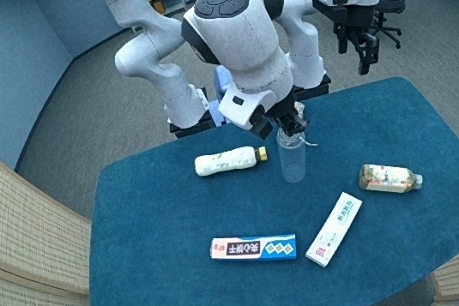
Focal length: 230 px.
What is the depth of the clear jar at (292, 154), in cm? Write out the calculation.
Actual span ≈ 6.4 cm
Edges: (279, 154), (305, 154)
Span in the image = 305 − 279 = 26 px
Distance = focal length × actual span ÷ span in the image = 230 × 6.4 ÷ 26 = 56.6 cm
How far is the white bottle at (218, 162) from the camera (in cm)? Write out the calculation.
Actual span ≈ 20.0 cm
Edges: (194, 167), (259, 154)
Span in the image = √((259 − 194)² + (167 − 154)²) = 66 px
Distance = focal length × actual span ÷ span in the image = 230 × 20.0 ÷ 66 = 69.7 cm
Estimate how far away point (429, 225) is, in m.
0.461
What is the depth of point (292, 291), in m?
0.476
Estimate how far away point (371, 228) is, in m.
0.515
